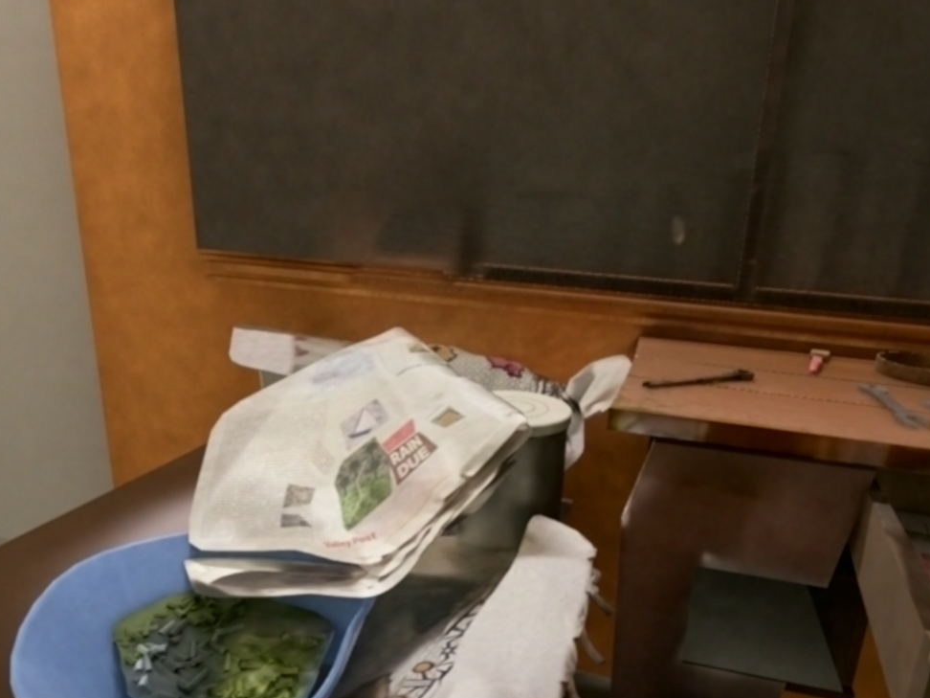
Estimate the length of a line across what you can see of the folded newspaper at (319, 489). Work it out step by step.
Real size ≈ 44.1 cm
Edge pixels: (204, 596), (451, 367)
Apparent size = √((451 − 204)² + (596 − 367)²) = 337 px
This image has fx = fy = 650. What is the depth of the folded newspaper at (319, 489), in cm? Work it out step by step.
Depth = focal length × real size / apparent size = 650 × 44.1 / 337 = 85.1 cm
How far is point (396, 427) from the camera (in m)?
0.880
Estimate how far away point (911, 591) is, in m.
0.489
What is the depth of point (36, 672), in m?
0.605
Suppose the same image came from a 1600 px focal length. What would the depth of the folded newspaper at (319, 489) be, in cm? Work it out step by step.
Depth = focal length × real size / apparent size = 1600 × 44.1 / 337 = 209.4 cm
